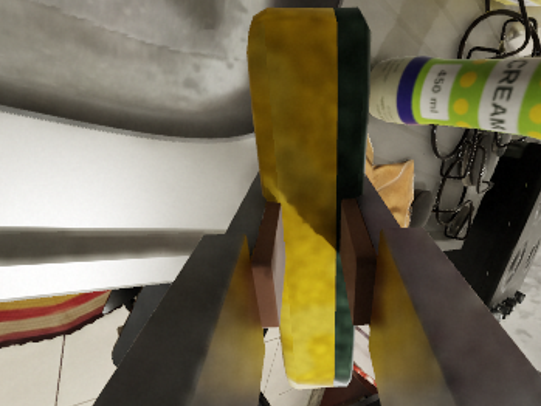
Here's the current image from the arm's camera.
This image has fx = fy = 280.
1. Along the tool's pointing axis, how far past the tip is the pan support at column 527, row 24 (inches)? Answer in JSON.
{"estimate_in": 13.4}
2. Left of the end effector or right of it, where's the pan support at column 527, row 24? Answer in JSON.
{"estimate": "right"}
